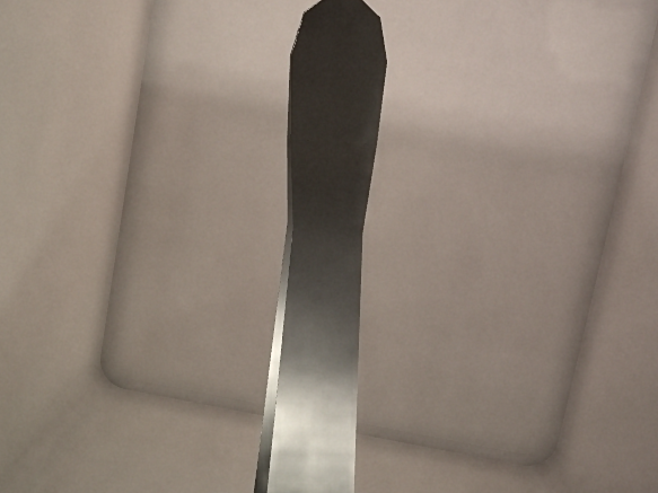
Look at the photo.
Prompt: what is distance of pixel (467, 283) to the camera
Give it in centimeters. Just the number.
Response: 27.0

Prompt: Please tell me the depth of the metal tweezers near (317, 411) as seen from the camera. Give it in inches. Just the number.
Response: 3.2

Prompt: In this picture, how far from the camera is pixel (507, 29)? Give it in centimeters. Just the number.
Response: 25.2

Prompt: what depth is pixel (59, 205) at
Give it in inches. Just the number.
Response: 8.3

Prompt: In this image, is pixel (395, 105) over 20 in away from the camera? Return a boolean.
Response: false

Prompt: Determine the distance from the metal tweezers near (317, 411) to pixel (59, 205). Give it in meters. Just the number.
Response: 0.153

